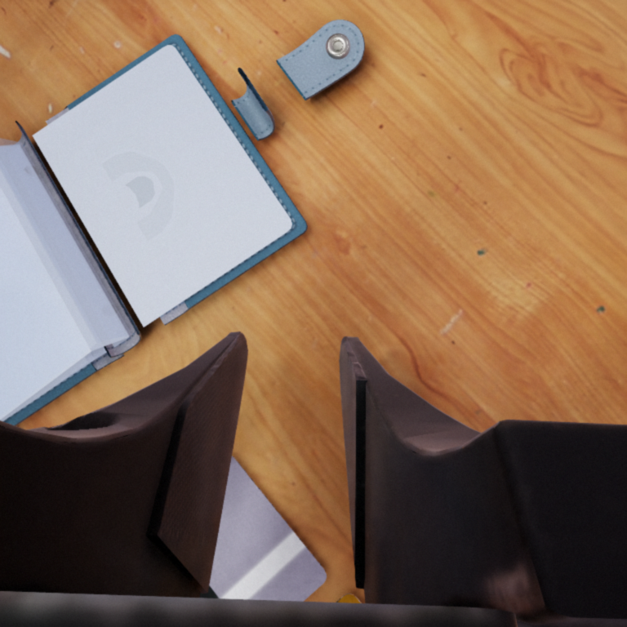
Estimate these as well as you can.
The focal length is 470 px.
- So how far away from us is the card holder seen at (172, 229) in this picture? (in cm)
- ~18.5 cm
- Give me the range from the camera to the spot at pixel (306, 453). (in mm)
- ~174 mm
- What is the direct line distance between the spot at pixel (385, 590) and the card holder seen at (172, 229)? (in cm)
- ~14.8 cm
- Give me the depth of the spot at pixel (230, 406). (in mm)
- ~129 mm
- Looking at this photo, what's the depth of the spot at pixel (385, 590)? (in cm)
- ~8.3 cm
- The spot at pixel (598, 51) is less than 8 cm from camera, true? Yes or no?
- no
